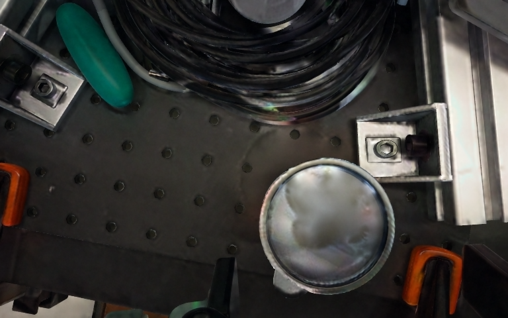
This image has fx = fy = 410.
The side of the gripper that the coiled black cable at pixel column 176, row 48 is on is the left.
Relative to the end effector, point column 147, row 139 falls on the left.
For the fingertips to be even with point column 438, row 191, the arm must advance 6.8 cm.
